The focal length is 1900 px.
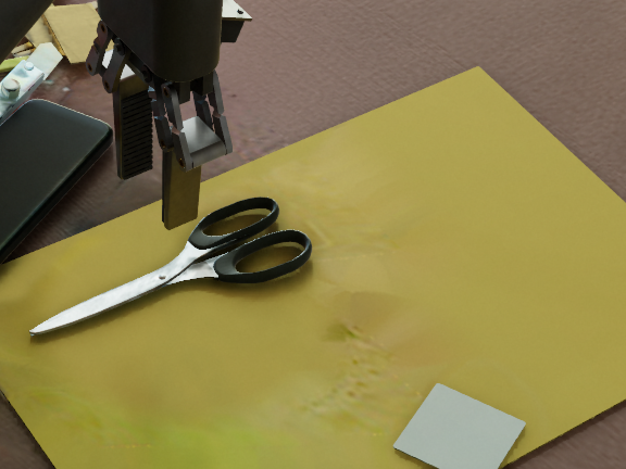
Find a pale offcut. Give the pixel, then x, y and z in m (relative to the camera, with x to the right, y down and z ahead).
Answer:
[437,441], at (0.073, 0.122, 1.123)

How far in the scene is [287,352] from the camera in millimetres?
1169

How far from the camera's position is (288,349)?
1.17 m

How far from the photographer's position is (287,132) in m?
1.32

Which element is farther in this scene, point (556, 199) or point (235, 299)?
point (556, 199)

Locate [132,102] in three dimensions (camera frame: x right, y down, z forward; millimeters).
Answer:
(-107, -78, 1122)

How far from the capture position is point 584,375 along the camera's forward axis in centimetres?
117.3

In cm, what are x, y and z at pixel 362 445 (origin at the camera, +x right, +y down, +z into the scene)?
(2.9, 12.4, 111.9)

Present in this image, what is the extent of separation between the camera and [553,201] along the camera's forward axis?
4.222 feet

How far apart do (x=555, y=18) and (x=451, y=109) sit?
0.14 m

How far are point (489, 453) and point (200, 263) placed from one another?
8.95 inches

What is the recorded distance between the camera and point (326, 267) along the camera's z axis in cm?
122.5

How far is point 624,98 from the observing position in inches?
54.21

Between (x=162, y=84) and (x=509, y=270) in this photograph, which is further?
(x=509, y=270)

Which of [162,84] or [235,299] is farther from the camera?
[235,299]

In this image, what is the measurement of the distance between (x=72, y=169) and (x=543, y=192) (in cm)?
31.8

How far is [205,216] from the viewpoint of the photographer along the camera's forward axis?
4.060 ft

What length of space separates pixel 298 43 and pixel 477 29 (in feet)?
0.45

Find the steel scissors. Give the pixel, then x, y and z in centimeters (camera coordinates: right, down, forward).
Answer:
[212,244], at (-6.5, 0.7, 122.1)
